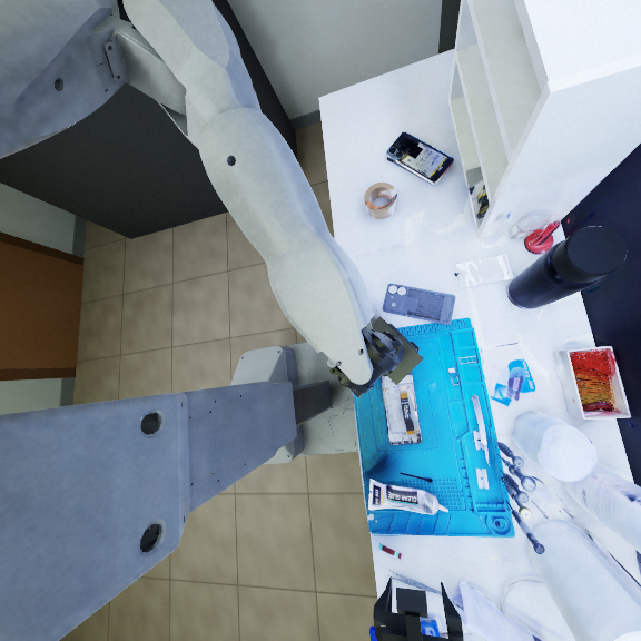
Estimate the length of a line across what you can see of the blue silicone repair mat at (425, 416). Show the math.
Actual size ≈ 45.8 cm
Opposite edges: (412, 325), (442, 536)
Size in pixels = sqrt((442 - 412)^2 + (536 - 325)^2) = 213 px
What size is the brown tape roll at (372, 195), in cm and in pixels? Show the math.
Actual size ≈ 8.6 cm
Opposite edges: (364, 200), (398, 200)
Size in pixels = 398 - 364 = 34 px
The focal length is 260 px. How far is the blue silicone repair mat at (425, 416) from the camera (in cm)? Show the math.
Distance from the camera = focal length * actual size / size in pixels = 260 * 45.8 / 213 = 55.9 cm
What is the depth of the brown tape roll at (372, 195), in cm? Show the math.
Distance from the camera = focal length * actual size / size in pixels = 260 * 8.6 / 34 = 65.8 cm
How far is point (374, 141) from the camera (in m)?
0.750
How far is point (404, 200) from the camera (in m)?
0.701
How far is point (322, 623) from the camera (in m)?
1.270
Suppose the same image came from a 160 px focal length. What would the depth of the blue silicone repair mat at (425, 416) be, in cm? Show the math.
Distance from the camera = focal length * actual size / size in pixels = 160 * 45.8 / 213 = 34.4 cm
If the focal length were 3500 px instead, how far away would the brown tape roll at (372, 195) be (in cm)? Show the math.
Distance from the camera = focal length * actual size / size in pixels = 3500 * 8.6 / 34 = 885.3 cm
